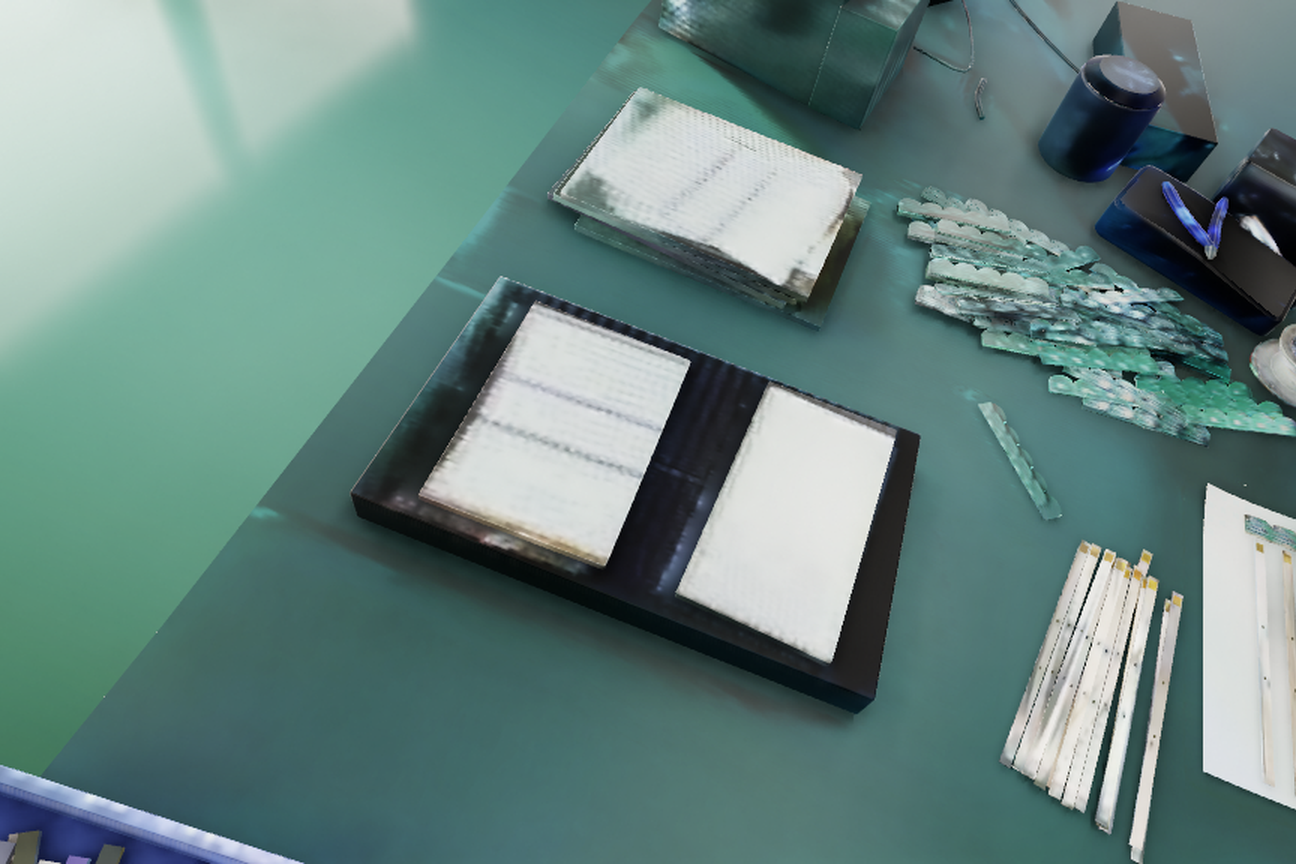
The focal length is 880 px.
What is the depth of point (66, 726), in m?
1.289
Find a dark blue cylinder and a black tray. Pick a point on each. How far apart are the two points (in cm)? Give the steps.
Dark blue cylinder: at (1121, 114), depth ≈ 102.2 cm
Black tray: at (647, 582), depth ≈ 68.5 cm
Difference in the image plane ≈ 73.0 cm
Depth difference = 102.2 - 68.5 = 33.7 cm
Straight-line distance = √(difference in the image plane² + depth difference²) = √(73.0² + 33.7²) = 80.4 cm
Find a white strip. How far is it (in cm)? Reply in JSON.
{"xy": [1143, 801], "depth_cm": 68.3}
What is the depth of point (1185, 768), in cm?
70.7
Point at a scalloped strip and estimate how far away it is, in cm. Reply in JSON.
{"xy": [1056, 330], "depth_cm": 92.7}
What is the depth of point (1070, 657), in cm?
73.9
